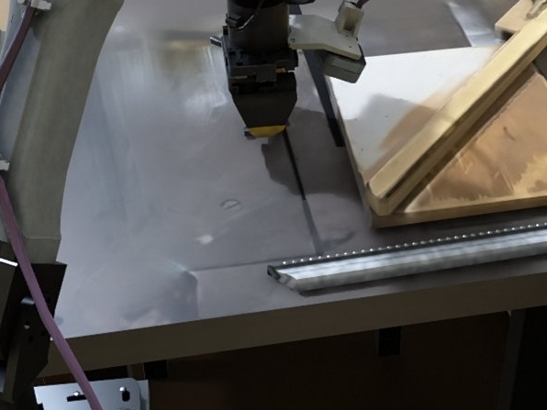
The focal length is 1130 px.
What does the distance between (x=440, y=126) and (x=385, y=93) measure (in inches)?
3.83

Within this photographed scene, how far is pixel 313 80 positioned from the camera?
3.881 feet

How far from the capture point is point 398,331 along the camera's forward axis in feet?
7.087

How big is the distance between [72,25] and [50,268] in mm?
159

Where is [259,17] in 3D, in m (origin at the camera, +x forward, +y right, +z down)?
(1.008, -0.013, -0.167)

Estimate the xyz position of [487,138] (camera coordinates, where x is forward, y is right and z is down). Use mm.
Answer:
(1071, 205, -63)

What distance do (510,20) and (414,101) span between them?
6.87 inches

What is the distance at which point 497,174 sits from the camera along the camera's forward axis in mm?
1028

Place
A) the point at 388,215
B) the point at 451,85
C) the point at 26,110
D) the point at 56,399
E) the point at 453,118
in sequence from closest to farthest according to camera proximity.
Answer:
the point at 26,110 → the point at 56,399 → the point at 388,215 → the point at 453,118 → the point at 451,85

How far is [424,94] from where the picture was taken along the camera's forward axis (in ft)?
3.708

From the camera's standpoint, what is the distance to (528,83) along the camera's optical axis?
1.143m

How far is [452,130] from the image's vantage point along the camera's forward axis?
105.0cm

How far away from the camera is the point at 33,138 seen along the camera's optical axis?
718 mm

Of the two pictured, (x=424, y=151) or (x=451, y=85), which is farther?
(x=451, y=85)

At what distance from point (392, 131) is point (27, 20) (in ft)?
1.514

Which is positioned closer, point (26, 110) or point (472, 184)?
point (26, 110)

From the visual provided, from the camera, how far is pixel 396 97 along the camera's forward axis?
1.127 meters
